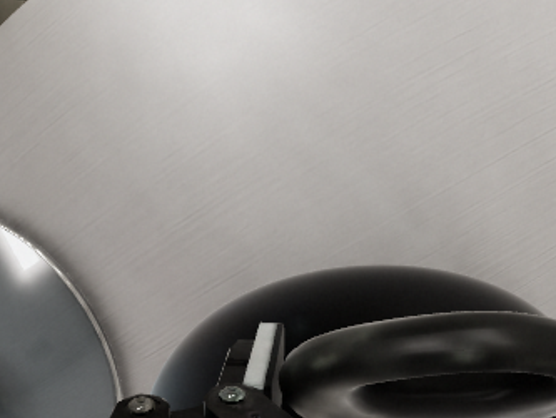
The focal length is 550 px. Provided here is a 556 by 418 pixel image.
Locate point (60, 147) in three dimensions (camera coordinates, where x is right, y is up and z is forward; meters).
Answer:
(-0.135, 0.039, 0.327)

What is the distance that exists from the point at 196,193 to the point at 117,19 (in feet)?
0.38

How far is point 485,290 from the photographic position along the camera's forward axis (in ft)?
0.69

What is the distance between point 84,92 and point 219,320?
0.575 feet

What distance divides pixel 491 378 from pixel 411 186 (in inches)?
8.01

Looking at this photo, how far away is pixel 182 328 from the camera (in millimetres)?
348

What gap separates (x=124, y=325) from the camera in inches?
13.83

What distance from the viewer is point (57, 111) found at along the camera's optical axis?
12.65 inches

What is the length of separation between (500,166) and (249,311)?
181 millimetres

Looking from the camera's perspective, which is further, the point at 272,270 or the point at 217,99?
the point at 272,270

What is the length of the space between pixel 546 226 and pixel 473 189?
0.179 ft

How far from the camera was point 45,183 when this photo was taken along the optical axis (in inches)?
13.10

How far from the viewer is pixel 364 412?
119 millimetres

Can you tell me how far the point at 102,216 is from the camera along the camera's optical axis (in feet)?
1.10

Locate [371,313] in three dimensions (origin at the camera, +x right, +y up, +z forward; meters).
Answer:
(0.033, -0.037, 0.192)

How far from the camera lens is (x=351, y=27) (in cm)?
29.6

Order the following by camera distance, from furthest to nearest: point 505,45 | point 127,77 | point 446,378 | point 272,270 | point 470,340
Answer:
1. point 272,270
2. point 127,77
3. point 505,45
4. point 446,378
5. point 470,340

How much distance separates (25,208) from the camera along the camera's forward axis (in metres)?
0.34

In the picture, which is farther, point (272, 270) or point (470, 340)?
point (272, 270)

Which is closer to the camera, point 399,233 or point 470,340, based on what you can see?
point 470,340

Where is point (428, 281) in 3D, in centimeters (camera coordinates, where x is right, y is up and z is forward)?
(5.8, -2.8, 20.7)

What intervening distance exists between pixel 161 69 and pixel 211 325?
15.9cm

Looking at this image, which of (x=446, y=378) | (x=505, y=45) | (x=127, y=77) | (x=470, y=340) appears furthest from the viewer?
(x=127, y=77)
